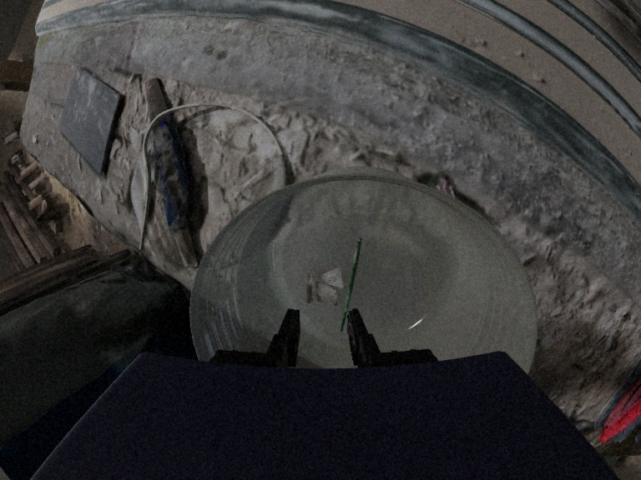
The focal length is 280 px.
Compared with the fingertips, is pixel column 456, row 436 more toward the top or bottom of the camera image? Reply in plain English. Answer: Pixel column 456, row 436 is nearer the bottom of the camera image than the fingertips.
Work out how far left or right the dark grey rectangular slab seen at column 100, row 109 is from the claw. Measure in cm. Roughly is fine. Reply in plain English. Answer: The off-center distance of the dark grey rectangular slab from the gripper centerline is 31 centimetres left.
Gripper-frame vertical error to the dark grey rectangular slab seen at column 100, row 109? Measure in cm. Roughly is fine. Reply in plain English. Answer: In the gripper's frame, the vertical correction needed to align with the dark grey rectangular slab seen at column 100, row 109 is 21 centimetres up.
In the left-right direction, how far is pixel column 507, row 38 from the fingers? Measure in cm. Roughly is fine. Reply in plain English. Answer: To line the gripper up with pixel column 507, row 38, it needs to move 15 centimetres right.
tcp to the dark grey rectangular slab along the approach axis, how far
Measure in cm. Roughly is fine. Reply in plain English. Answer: Depth-wise, along the approach, the dark grey rectangular slab lies in front of the fingers by 15 centimetres.
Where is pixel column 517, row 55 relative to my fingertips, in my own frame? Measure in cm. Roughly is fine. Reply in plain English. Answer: The three-part move needed to put the fingertips on pixel column 517, row 55 is 16 centimetres right, 20 centimetres up and 2 centimetres forward.
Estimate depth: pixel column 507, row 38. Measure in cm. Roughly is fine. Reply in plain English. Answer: Pixel column 507, row 38 sits 14 centimetres from the camera.
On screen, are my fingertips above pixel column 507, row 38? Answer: No.
